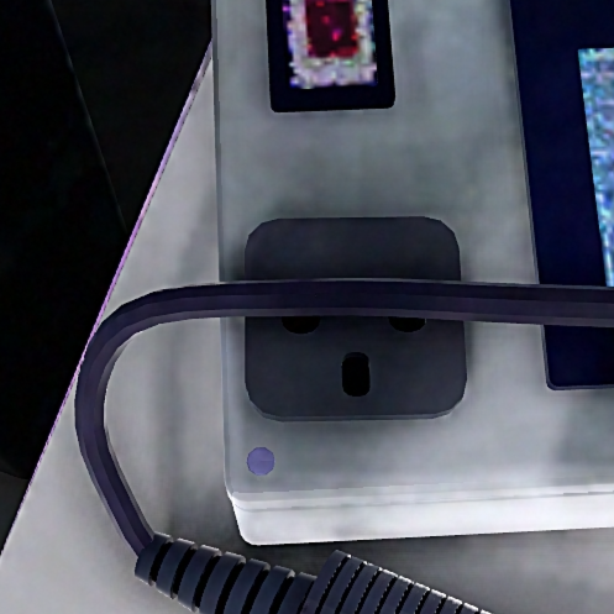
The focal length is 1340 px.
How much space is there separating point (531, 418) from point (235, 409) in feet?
0.17

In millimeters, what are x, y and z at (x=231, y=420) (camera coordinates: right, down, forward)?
(-13, 20, 238)

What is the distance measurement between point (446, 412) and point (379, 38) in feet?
0.24

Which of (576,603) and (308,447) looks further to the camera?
(576,603)

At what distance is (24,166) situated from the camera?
0.54 meters

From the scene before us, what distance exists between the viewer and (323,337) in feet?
0.78

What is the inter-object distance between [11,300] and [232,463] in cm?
36.4

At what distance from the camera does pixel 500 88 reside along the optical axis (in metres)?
0.26

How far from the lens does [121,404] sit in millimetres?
310

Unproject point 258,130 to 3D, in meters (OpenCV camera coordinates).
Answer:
(-0.009, -0.034, 0.253)

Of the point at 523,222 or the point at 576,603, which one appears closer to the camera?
the point at 523,222

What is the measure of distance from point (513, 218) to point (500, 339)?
24mm

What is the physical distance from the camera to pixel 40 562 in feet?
0.98

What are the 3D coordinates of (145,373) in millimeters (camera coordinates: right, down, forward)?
(-38, 15, 312)

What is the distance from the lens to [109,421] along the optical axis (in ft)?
1.01

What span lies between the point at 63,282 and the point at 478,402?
17.24 inches

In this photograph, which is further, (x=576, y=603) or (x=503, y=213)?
(x=576, y=603)

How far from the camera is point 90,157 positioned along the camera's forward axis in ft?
2.04

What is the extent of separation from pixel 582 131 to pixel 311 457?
8.0cm

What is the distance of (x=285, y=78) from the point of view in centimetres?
25.5

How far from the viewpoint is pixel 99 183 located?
651mm
